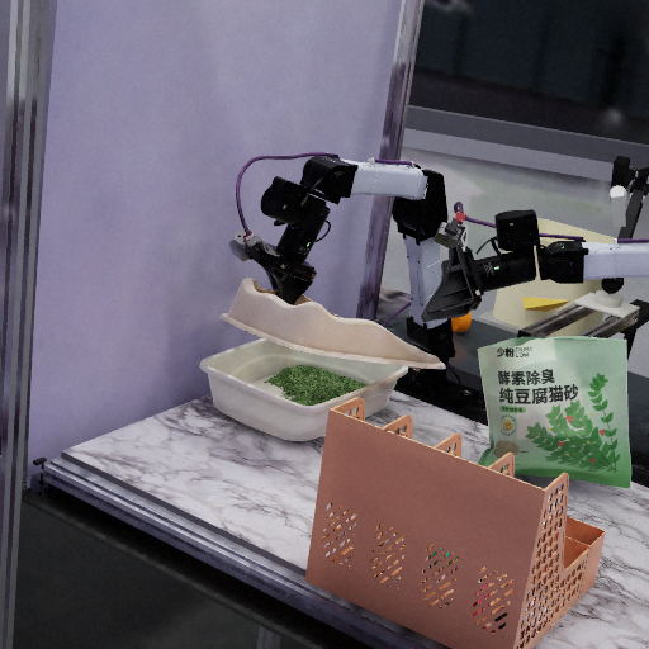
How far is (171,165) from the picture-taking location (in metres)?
2.23

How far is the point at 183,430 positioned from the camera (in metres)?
2.31

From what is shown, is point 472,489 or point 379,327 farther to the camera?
point 379,327

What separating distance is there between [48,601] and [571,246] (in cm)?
161.8

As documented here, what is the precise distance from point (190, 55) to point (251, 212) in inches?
15.24

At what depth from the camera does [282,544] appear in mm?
1969

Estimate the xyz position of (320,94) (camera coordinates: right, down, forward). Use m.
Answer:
(-0.009, -0.458, 2.569)

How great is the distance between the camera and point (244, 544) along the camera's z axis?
1.97m

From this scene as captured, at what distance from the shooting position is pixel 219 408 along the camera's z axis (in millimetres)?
2390

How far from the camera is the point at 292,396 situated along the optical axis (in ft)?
8.22

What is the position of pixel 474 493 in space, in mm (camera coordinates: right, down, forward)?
(196, 221, 1689)

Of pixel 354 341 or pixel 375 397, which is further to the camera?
pixel 375 397

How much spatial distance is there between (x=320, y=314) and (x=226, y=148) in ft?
1.43

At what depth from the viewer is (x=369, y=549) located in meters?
1.80

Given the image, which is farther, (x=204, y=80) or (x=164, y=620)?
(x=164, y=620)

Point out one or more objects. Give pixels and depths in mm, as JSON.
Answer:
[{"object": "orange file organizer", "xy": [515, 520], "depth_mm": 1664}]

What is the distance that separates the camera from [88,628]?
3014 mm

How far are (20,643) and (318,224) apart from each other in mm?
1304
